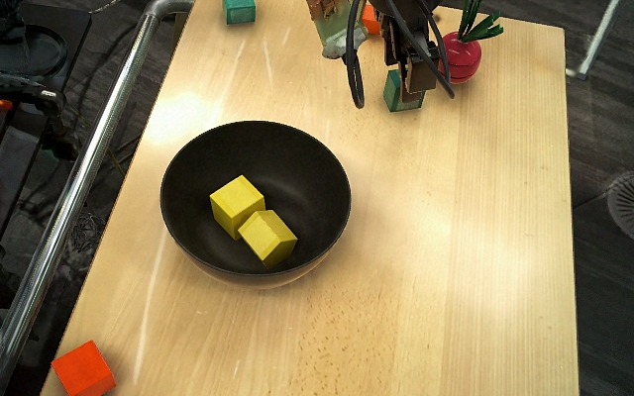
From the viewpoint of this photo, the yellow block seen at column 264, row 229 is 679 mm away.
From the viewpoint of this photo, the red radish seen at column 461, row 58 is 817 mm away.
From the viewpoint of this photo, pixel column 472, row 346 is 673 mm away.
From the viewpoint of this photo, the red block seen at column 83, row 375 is 598 mm away.
